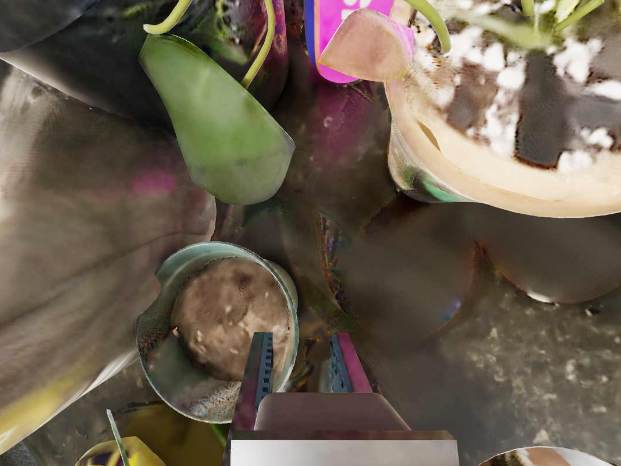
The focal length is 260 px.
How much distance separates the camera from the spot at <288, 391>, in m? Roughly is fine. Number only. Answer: 0.21
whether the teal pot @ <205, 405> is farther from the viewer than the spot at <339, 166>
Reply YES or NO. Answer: NO
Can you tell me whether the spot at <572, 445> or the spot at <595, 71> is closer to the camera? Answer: spot at <595, 71>
